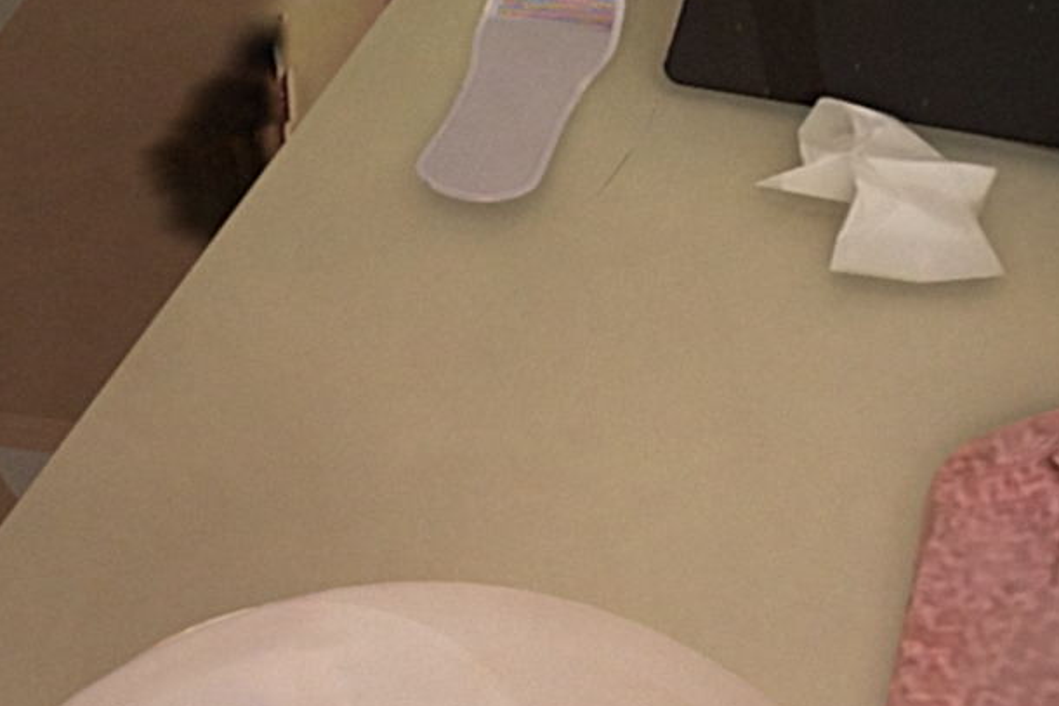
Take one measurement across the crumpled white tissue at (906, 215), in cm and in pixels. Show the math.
Actual size ~ 9.8 cm
Endpoints: (802, 164), (998, 260)
Apparent size = sqrt((998 - 802)**2 + (260 - 164)**2) = 218 px
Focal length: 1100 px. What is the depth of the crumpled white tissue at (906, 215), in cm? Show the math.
Depth = focal length * actual size / apparent size = 1100 * 9.8 / 218 = 49.4 cm
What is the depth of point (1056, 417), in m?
0.442
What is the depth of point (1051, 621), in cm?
38.8
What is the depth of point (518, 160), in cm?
53.9
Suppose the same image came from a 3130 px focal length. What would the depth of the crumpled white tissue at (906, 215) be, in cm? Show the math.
Depth = focal length * actual size / apparent size = 3130 * 9.8 / 218 = 140.7 cm
